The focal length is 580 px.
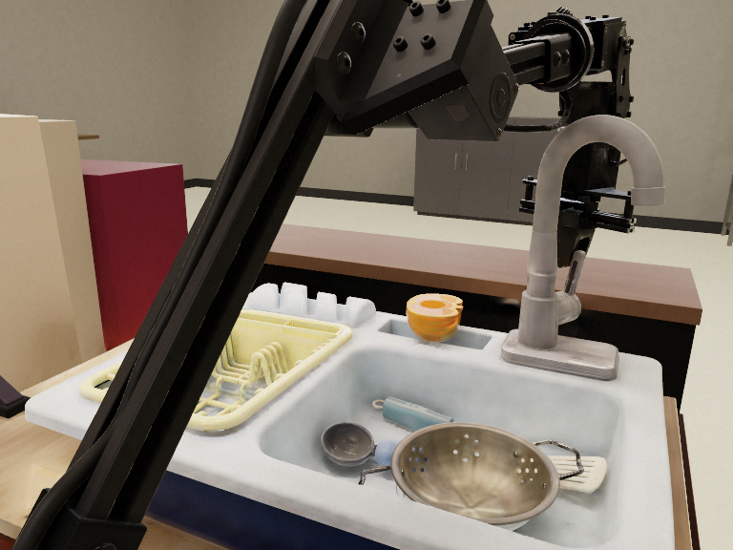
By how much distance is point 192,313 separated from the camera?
0.181 m

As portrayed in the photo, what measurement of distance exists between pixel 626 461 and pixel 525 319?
5.86 inches

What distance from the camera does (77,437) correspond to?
359 mm

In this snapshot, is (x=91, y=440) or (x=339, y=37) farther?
(x=339, y=37)

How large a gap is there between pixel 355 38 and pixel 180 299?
0.112 m

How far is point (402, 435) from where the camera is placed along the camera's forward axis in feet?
1.497

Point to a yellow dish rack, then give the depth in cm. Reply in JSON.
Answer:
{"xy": [285, 335], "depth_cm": 50.3}

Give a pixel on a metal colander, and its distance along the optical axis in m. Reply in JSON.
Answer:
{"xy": [494, 487], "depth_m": 0.378}

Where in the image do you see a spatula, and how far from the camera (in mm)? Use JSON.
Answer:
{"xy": [416, 412], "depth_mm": 457}

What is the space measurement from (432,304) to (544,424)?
132mm

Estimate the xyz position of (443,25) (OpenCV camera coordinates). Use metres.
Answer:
(0.028, -0.090, 0.208)

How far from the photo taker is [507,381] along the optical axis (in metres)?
0.446

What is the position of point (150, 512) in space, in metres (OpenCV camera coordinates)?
(-0.142, 0.156, 0.380)

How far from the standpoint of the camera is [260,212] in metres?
0.203

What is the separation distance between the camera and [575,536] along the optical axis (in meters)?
0.353

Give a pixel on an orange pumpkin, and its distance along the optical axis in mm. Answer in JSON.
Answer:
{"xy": [423, 316], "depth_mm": 472}

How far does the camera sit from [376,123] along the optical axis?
0.220 m

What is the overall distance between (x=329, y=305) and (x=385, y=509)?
0.262m

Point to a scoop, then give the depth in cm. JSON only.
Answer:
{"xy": [356, 446], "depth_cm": 42.7}

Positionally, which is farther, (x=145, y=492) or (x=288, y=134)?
(x=288, y=134)

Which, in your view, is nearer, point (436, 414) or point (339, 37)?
point (339, 37)

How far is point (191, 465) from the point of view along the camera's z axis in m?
0.322
